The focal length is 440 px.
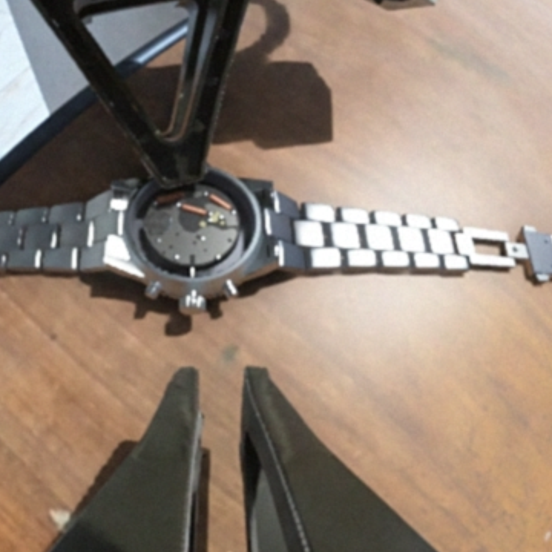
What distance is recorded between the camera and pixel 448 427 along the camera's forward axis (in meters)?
0.128

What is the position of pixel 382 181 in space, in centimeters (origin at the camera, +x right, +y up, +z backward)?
(4.0, 3.5, -15.9)

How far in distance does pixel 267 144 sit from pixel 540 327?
12.3 centimetres

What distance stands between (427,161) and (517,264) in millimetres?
53

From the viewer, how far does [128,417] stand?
0.367 ft

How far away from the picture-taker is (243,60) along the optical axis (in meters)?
0.174

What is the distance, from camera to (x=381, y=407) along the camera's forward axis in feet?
0.414

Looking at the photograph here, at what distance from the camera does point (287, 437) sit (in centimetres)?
6.5

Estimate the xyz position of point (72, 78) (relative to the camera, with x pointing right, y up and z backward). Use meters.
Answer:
(-0.245, 0.262, -0.483)

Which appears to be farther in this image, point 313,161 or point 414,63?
point 414,63

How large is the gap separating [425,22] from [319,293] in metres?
0.186

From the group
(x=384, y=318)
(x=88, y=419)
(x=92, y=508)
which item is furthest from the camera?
(x=384, y=318)

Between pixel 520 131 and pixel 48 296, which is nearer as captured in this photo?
pixel 48 296

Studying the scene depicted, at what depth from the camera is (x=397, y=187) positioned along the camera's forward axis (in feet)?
0.523

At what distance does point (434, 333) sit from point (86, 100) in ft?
0.498

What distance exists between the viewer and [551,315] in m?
0.153

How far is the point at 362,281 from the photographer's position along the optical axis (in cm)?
14.1

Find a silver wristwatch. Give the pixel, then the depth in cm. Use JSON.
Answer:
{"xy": [250, 223], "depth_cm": 13.6}
